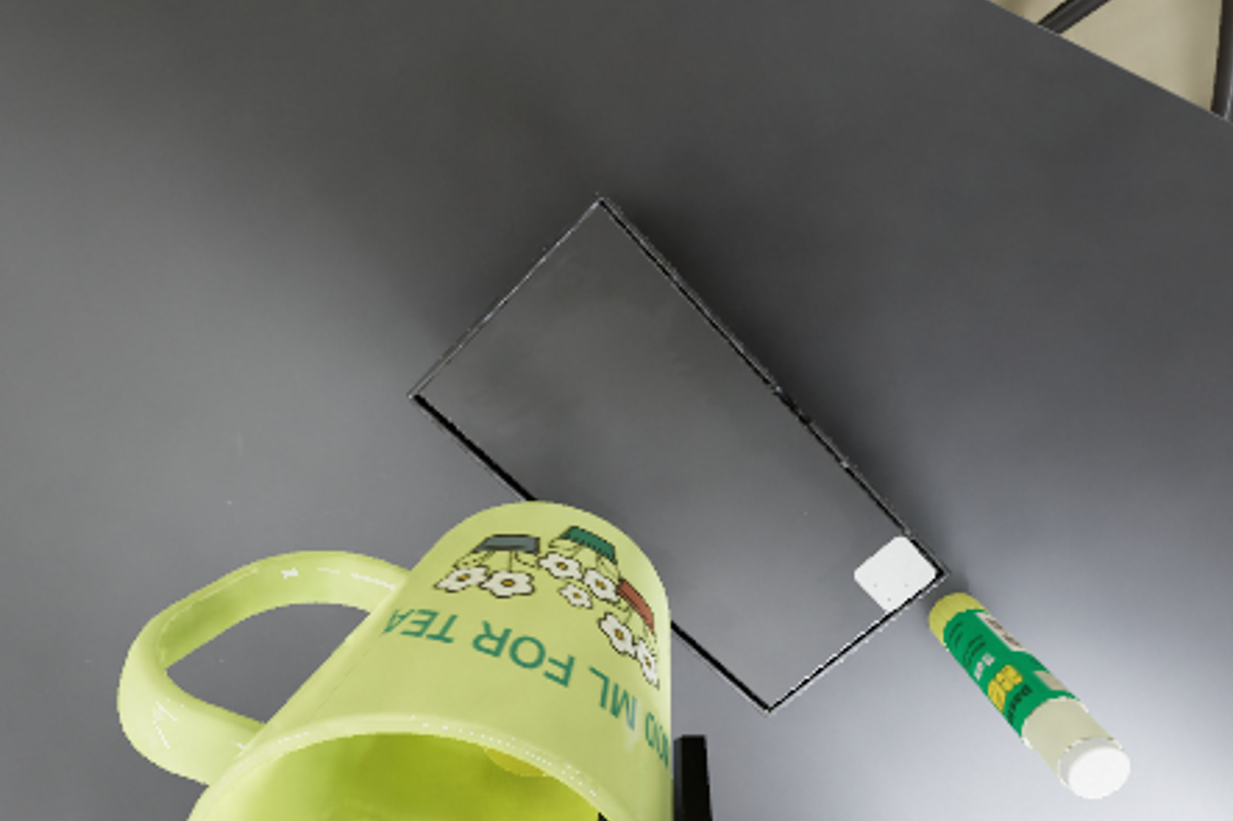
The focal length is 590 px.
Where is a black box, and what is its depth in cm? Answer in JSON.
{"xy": [610, 374], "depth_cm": 21.1}
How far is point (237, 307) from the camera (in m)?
0.270
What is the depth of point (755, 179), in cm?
26.5
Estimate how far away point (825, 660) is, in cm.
24.9
